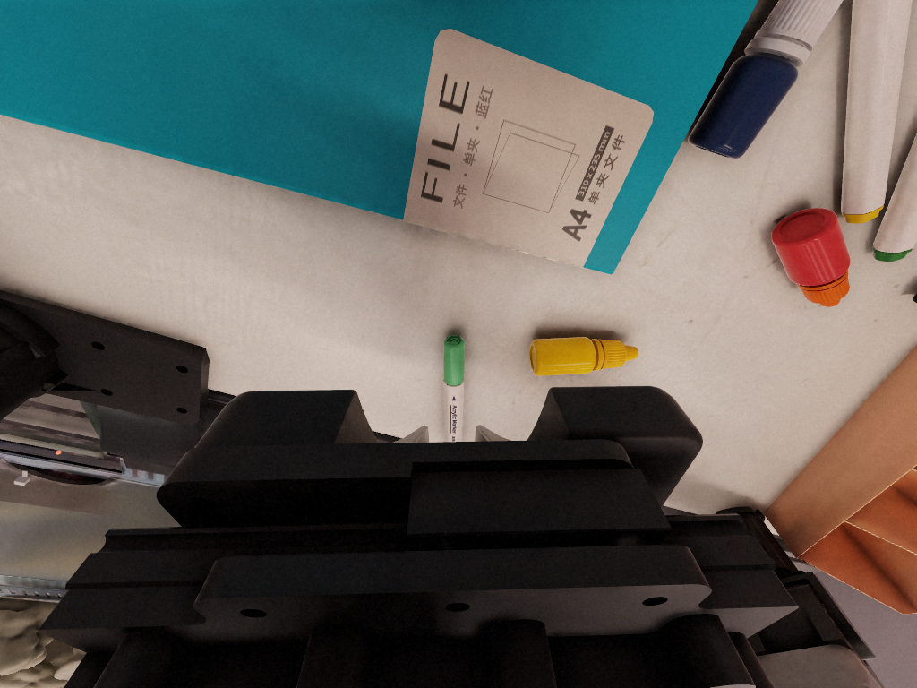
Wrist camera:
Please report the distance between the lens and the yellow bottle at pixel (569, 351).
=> 18.5 cm
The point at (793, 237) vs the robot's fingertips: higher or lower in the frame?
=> Higher
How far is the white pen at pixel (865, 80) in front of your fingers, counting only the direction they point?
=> 4.0 cm
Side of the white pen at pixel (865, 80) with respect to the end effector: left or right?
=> Right
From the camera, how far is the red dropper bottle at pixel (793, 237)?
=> 15.0 cm
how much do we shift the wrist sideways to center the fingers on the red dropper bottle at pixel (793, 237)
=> 15.4 cm to the right
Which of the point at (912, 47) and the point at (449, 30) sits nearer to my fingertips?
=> The point at (449, 30)
